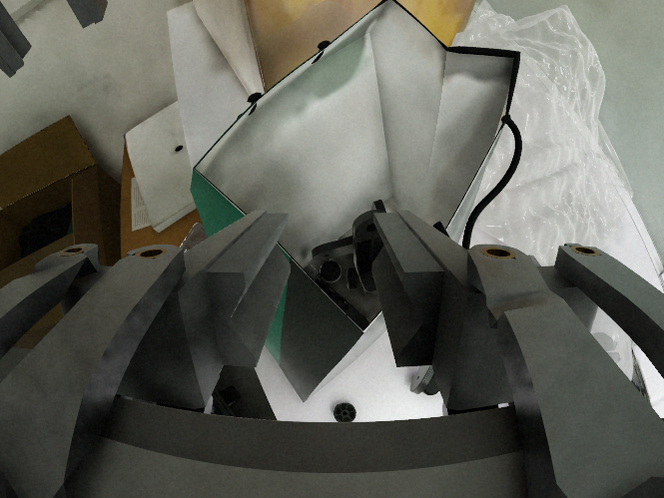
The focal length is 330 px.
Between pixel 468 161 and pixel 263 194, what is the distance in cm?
17.5

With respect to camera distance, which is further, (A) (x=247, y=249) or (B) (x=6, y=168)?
(B) (x=6, y=168)

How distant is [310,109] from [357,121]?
0.185ft

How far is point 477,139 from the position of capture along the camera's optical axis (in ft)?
0.791

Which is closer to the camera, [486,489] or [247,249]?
[486,489]

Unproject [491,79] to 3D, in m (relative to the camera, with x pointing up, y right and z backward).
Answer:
(0.121, 0.114, -0.198)

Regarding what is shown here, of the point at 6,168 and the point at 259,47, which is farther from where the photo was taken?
the point at 6,168

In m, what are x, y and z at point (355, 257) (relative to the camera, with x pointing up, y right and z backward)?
(-0.009, 0.024, -0.335)

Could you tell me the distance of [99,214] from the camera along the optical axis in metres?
0.649

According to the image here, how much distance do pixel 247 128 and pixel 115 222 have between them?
0.705 m

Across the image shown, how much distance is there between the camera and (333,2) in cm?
24.8

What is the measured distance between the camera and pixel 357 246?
33.0 centimetres

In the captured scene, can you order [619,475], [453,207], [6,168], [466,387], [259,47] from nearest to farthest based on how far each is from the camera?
[619,475], [466,387], [259,47], [453,207], [6,168]

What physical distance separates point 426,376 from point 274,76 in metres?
0.329

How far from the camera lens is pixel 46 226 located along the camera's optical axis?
75.7 cm

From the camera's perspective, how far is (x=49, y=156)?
0.619 m

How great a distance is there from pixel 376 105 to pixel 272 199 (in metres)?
0.131

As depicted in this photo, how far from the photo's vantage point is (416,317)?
0.065 m

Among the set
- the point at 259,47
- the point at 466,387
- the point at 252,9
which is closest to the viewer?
the point at 466,387

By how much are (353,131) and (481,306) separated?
27.3 cm

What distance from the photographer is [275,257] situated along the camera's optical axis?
10.6cm

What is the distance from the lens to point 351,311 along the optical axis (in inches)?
13.00

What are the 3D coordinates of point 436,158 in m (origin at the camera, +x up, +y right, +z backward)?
(0.079, 0.091, -0.275)
